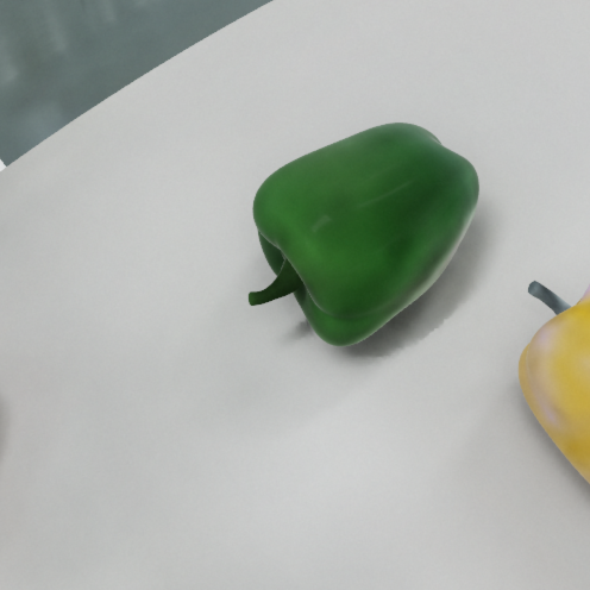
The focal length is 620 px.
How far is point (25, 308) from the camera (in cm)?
28.3
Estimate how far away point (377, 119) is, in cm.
31.9
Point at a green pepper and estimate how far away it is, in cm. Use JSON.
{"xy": [375, 242], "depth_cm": 21.2}
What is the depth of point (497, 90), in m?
0.323
